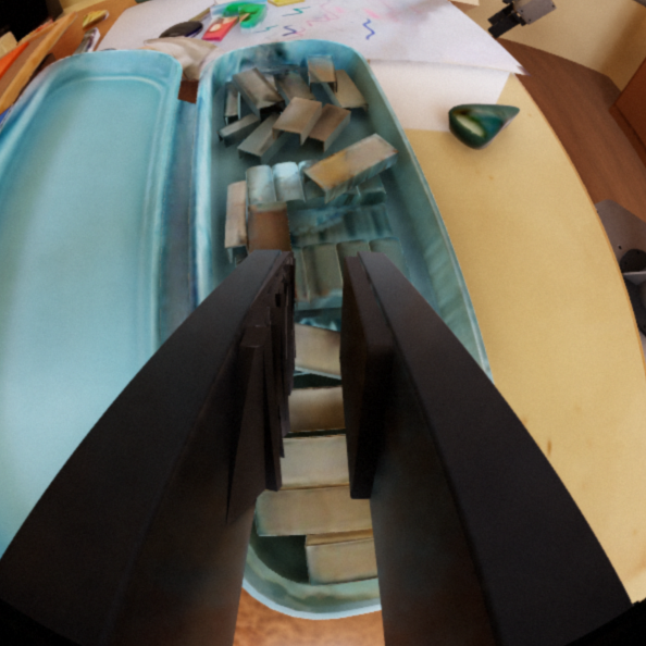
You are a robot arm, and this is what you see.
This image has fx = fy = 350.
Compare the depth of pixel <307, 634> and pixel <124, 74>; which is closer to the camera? Pixel <307, 634> is closest.
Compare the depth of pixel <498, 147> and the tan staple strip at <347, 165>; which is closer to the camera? The tan staple strip at <347, 165> is closest.
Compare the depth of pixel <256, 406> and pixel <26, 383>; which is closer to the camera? Pixel <256, 406> is closest.
